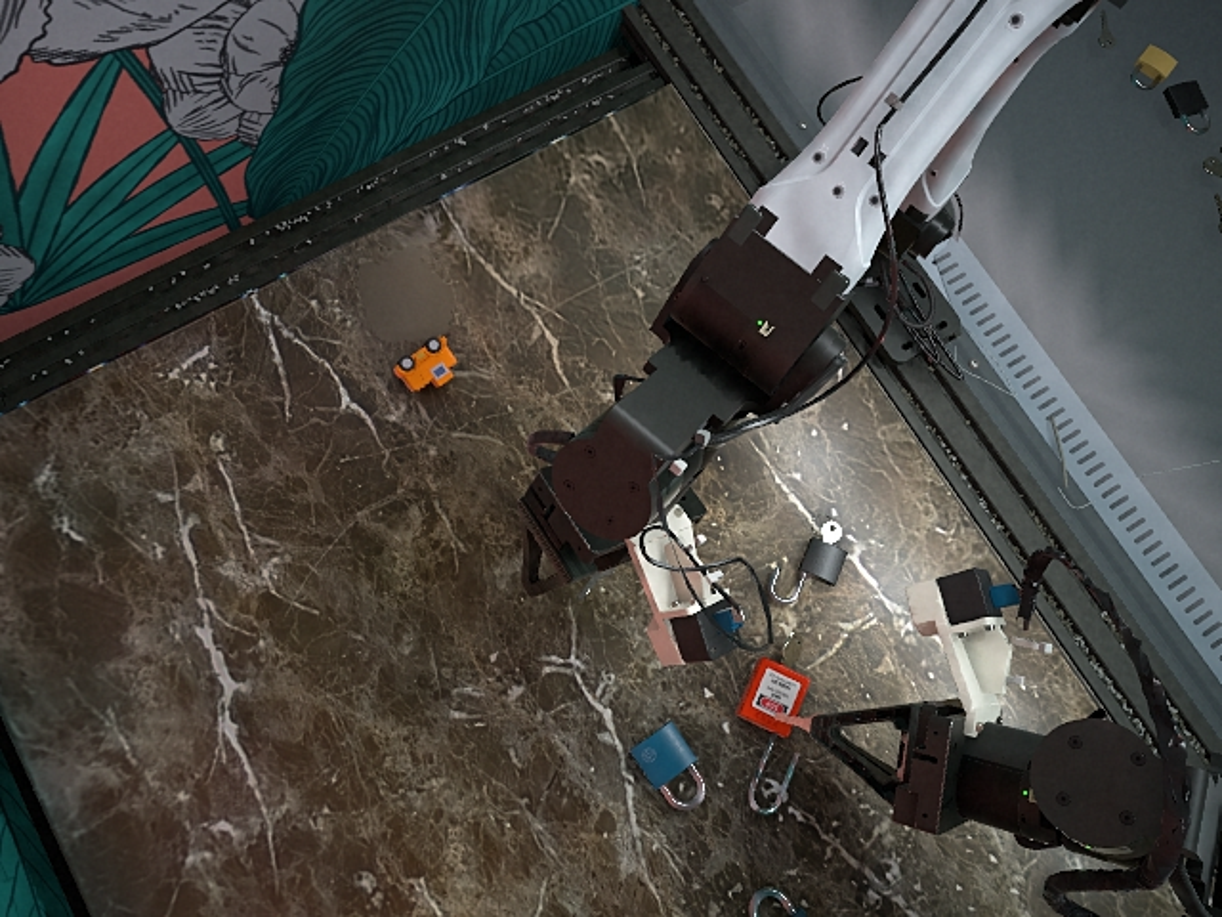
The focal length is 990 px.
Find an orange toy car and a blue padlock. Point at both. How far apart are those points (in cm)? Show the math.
Orange toy car: at (430, 362), depth ≈ 77.3 cm
Blue padlock: at (667, 763), depth ≈ 71.6 cm
Difference across the image ≈ 34.8 cm
Depth difference = 77.3 − 71.6 = 5.7 cm
Distance = √(difference across the image² + depth difference²) = √(34.8² + 5.7²) = 35.3 cm
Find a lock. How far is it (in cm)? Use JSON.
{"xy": [1180, 100], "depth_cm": 89.0}
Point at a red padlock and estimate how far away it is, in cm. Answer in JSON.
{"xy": [768, 679], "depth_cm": 73.0}
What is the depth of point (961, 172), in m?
0.66
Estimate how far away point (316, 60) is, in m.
0.74
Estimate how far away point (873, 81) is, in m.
0.44
